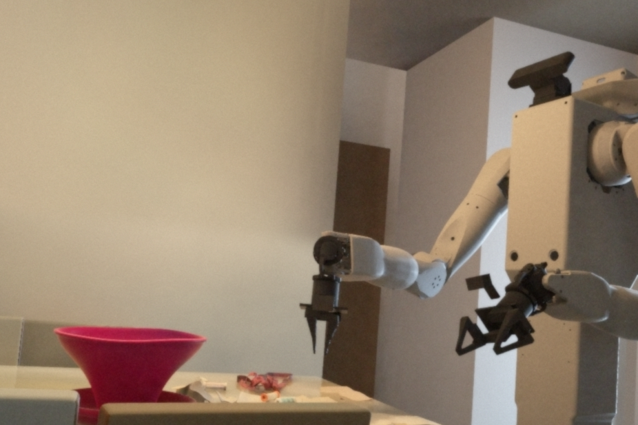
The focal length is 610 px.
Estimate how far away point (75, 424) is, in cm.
67.5
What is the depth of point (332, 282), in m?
1.30
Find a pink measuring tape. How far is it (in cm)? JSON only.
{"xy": [264, 381], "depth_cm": 160.3}
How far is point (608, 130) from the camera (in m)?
1.45
